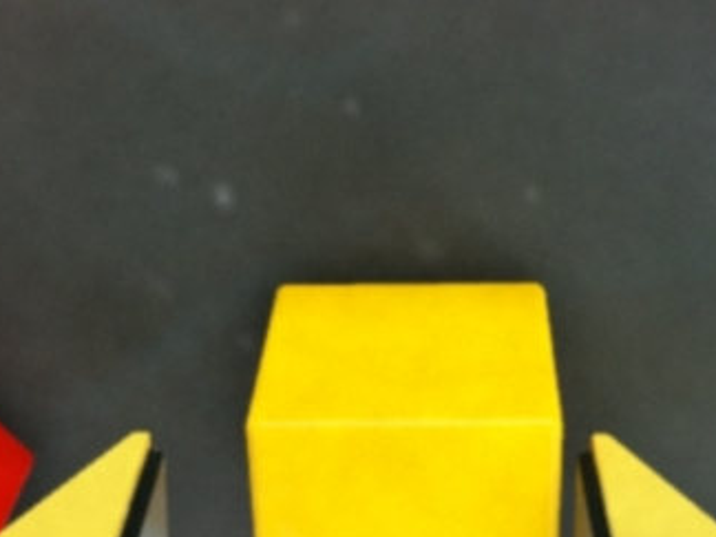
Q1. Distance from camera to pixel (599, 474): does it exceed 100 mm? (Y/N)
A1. Y

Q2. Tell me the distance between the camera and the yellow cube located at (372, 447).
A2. 138 mm

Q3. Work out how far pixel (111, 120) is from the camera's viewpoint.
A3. 157 mm

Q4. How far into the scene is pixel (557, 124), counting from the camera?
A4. 154 mm

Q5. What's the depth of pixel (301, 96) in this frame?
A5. 155 mm

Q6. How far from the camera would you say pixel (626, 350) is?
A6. 166 mm

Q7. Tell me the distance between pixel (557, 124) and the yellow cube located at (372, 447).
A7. 41 mm

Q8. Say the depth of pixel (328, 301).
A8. 159 mm

